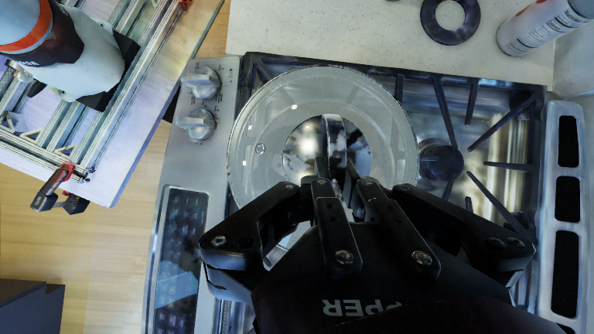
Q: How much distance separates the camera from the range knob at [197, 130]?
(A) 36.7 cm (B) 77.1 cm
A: A
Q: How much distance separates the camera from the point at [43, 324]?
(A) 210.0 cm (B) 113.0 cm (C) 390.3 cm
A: B
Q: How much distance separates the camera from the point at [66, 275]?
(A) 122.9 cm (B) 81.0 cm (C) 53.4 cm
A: A
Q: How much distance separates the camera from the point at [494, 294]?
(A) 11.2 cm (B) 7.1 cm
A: B
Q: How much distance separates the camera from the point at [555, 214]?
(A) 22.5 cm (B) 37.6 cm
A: B
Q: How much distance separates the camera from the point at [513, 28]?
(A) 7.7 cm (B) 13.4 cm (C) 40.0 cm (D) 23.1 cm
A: C
